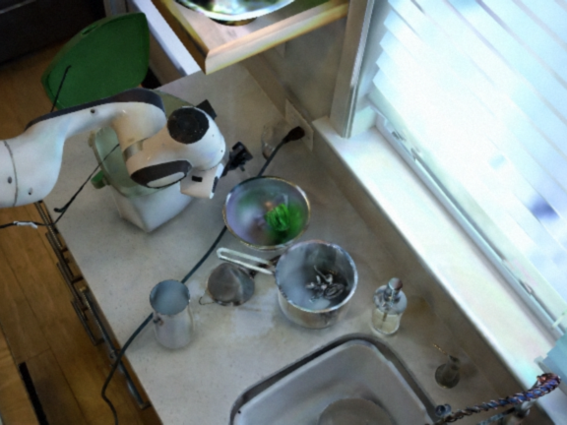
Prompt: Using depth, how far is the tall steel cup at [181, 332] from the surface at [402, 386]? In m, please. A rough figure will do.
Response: 0.5 metres

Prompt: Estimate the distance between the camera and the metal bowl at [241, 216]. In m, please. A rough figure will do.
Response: 1.9 metres

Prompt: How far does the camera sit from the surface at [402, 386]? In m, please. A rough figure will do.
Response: 1.8 metres

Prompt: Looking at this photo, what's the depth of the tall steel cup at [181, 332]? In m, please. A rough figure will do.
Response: 1.7 metres

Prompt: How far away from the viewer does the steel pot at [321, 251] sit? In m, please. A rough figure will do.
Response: 1.8 metres

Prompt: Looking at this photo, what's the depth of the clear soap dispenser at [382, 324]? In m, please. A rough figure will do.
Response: 1.8 metres

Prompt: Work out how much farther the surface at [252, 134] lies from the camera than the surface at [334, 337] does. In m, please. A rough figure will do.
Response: 0.3 metres

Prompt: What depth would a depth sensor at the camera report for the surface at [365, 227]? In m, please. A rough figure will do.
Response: 1.9 metres

